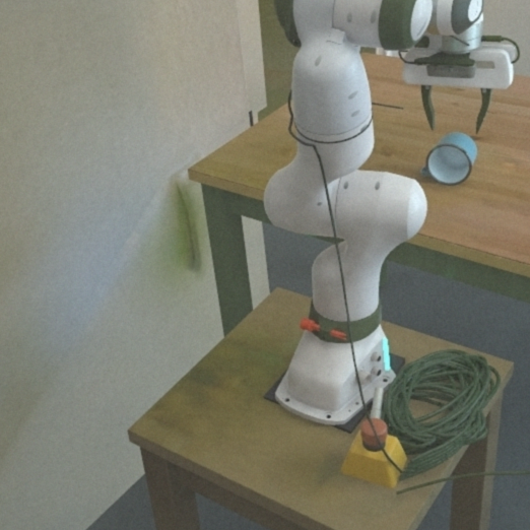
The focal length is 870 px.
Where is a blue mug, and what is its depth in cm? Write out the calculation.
Location: (450, 151)
Opposite edges: (440, 183), (462, 133)
Span in the image = √((462 − 440)² + (183 − 133)²) = 55 px
True span ≈ 10.9 cm
Distance = focal length × true span / span in the image = 870 × 10.9 / 55 = 172.4 cm
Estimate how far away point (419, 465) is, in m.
1.308
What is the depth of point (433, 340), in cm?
159.0
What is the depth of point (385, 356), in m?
1.493
